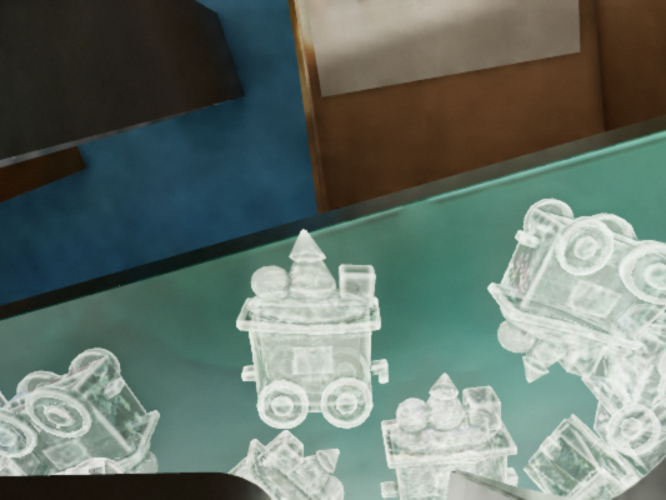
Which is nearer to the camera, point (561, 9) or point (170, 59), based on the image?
point (170, 59)

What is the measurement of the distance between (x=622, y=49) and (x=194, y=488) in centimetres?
73.5

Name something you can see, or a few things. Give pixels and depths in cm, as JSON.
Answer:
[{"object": "toy train wagon", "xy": [334, 365], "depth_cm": 20.8}]

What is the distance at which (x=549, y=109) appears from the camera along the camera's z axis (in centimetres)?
70.1

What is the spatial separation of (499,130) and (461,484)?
0.65 metres

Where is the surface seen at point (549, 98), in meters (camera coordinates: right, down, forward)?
(0.293, -0.206, 0.696)

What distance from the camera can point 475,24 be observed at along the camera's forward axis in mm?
662

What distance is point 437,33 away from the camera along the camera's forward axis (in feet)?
2.18

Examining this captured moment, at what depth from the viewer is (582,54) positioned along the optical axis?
0.68 m

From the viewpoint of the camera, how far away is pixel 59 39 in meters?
0.30

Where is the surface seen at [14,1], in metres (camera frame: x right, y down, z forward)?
(-0.167, -0.130, 0.268)

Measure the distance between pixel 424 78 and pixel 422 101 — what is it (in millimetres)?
31

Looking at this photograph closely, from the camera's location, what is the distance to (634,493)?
2.57 inches

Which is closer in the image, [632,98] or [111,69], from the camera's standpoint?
[111,69]

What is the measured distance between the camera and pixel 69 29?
321mm

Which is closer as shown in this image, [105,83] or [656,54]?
[105,83]

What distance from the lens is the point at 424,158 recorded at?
0.72 metres

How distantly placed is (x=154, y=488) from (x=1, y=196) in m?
0.80
